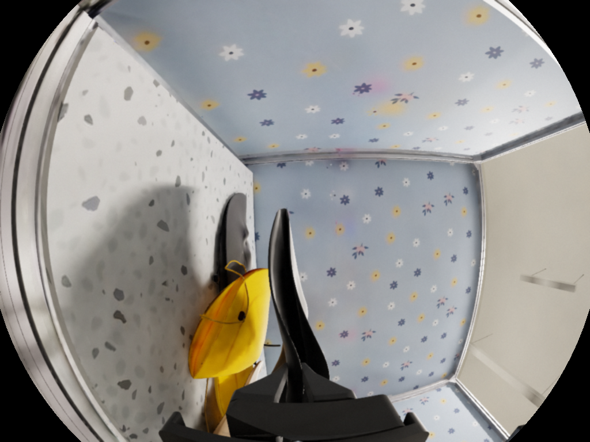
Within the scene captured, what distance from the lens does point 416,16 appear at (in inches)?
6.03

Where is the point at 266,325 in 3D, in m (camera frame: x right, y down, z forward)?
(-0.067, 0.247, 0.456)

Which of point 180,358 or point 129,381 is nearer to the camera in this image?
point 129,381

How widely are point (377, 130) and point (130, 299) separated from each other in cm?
68.7

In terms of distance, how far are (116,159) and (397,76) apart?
0.455 m

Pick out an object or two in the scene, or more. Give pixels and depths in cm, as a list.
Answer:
- yellow bucket hat (241, 319): 33.0 cm

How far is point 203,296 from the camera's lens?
1.096 feet

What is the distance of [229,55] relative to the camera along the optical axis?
24.6cm

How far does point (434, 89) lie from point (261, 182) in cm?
63.1

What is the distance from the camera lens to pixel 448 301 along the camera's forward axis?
0.774 metres

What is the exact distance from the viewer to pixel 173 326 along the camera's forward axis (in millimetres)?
230

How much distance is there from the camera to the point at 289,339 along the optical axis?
4.96 inches

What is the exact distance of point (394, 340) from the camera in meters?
0.790

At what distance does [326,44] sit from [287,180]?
0.552m

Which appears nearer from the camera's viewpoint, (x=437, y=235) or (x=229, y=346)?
(x=229, y=346)

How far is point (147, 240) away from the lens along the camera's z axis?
8.04 inches

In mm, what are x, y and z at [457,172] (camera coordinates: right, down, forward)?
(758, -224, 768)

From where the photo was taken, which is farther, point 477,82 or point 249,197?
point 249,197
